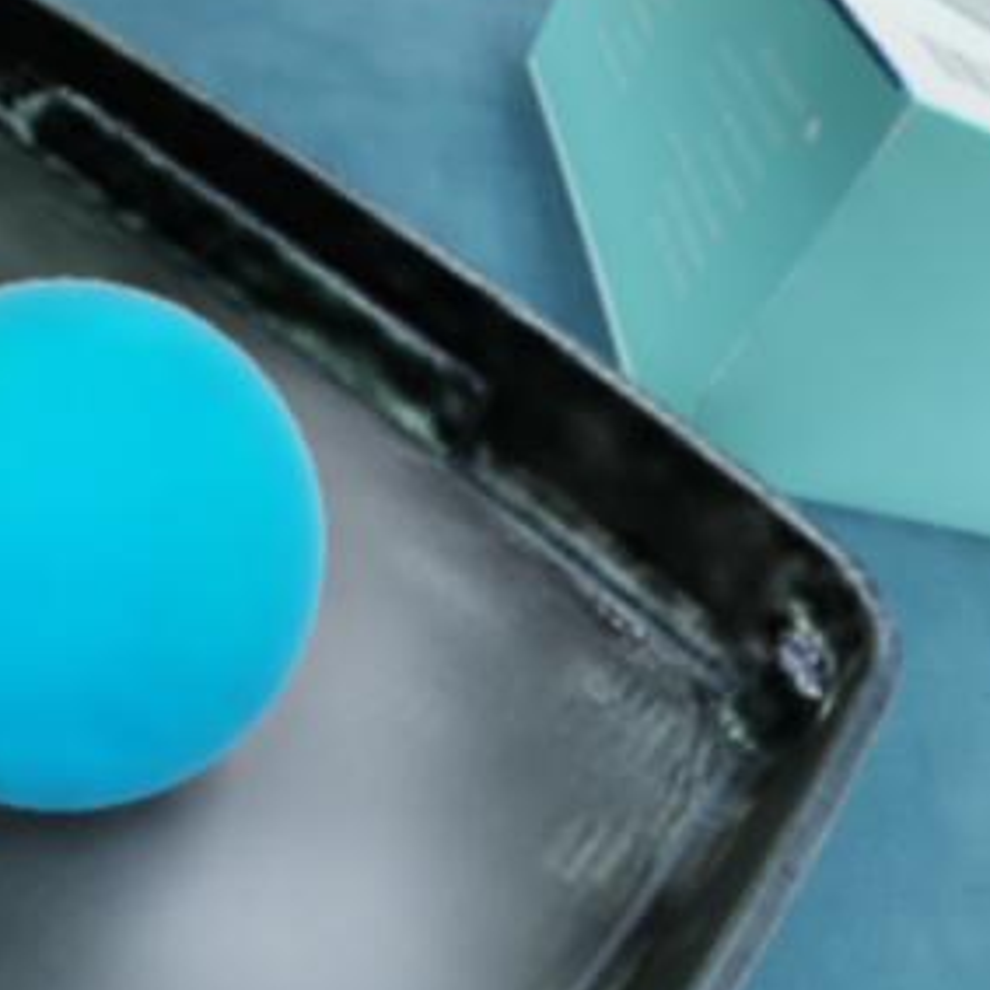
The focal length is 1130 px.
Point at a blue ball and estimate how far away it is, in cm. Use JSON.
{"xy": [103, 484], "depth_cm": 10.7}
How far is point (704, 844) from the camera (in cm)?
17.3
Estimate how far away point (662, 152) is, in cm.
22.9
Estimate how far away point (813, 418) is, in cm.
21.3
